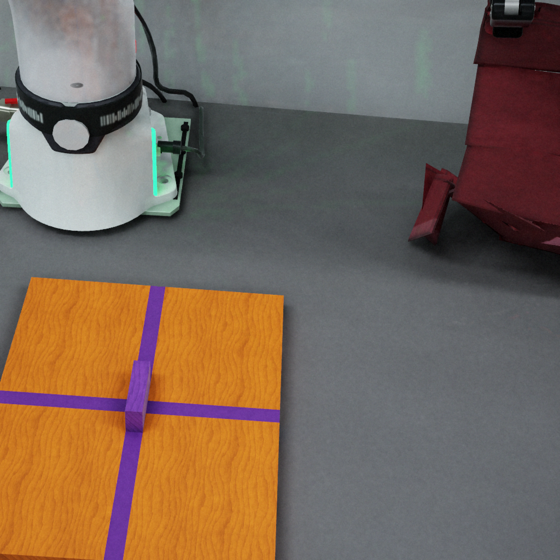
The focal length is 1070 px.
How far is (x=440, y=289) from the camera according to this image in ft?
3.485

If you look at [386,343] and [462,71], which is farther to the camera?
[462,71]

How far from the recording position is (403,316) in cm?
102.9

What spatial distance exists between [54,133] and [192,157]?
8.76 inches

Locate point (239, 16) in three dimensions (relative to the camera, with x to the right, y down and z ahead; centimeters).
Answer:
(-4.6, -30.1, 122.0)

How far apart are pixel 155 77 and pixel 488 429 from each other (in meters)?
0.552

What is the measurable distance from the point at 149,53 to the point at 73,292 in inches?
15.20

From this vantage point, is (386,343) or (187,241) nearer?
(386,343)

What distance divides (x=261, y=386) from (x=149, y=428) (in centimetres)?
10.6

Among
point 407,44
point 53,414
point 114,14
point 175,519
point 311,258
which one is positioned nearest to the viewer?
point 175,519

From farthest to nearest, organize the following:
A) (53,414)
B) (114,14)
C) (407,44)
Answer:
(407,44) > (114,14) > (53,414)

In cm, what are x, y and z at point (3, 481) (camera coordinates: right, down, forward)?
(-21.4, 15.6, 82.7)

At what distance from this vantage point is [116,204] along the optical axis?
3.506 ft

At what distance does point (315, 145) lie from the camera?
1.232m

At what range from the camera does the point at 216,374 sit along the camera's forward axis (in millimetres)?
927

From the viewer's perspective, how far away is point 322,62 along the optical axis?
1256 millimetres

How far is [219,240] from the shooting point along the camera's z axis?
1093 millimetres

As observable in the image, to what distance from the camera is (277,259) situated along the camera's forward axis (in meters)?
1.077

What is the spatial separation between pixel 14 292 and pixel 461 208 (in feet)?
1.582

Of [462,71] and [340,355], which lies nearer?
[340,355]

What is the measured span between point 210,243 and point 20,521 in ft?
1.250

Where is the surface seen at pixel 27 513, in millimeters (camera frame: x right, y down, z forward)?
(-190, 176, 807)

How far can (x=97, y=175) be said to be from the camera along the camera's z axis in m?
1.042
